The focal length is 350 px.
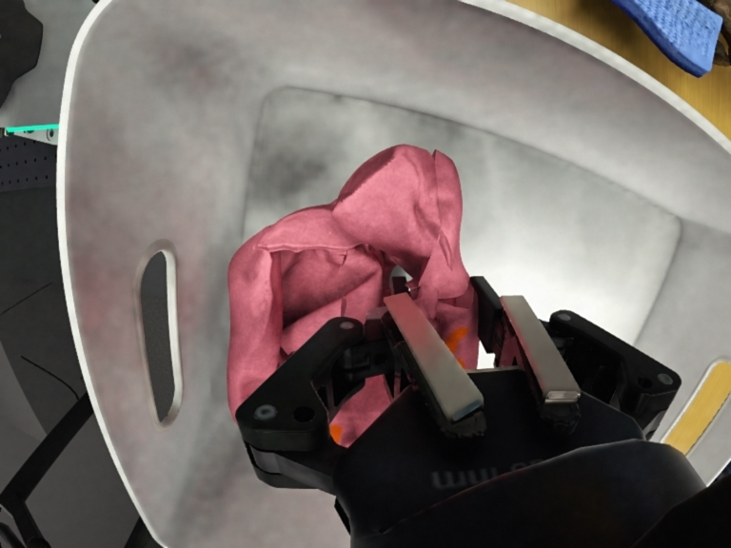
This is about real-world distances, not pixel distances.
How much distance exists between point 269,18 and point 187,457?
241mm

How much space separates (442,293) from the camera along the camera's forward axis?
5.72 inches

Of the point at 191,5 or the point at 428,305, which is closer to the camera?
the point at 191,5

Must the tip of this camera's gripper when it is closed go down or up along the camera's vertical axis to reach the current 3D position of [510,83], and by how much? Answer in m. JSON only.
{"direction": "up", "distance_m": 0.073}

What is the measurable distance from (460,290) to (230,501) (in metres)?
0.216

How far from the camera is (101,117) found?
0.074m

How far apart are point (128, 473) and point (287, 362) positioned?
4.39 inches

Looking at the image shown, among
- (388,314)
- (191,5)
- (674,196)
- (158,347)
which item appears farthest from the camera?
(158,347)

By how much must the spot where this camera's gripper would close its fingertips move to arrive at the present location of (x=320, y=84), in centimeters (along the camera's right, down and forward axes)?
(-6.1, -11.7, 0.4)

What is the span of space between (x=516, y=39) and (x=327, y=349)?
0.330ft

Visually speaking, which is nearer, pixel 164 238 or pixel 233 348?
pixel 164 238

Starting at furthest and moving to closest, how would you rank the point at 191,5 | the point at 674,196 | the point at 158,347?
the point at 158,347, the point at 674,196, the point at 191,5

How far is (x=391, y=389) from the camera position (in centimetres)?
12.0

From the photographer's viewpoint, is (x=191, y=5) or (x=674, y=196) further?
(x=674, y=196)

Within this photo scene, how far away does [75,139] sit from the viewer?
0.067 m

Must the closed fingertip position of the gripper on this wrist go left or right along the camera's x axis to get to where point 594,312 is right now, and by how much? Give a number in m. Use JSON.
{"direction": "right", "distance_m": 0.160}

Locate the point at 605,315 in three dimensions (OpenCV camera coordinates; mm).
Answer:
(210, 36, 252)

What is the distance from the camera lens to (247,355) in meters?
0.163

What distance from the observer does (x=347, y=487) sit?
6.3cm

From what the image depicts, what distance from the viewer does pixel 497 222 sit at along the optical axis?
227 mm

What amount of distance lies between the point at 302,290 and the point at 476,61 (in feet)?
0.461

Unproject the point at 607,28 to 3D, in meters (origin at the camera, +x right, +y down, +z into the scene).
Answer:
(0.185, -0.187, 0.171)

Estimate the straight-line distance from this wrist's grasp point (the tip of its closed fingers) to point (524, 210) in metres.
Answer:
0.107

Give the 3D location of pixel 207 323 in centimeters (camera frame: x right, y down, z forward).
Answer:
(-9.8, 3.1, 19.9)

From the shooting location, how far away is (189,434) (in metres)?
0.189

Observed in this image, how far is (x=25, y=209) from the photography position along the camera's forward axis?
33.2cm

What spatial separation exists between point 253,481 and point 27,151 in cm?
50.0
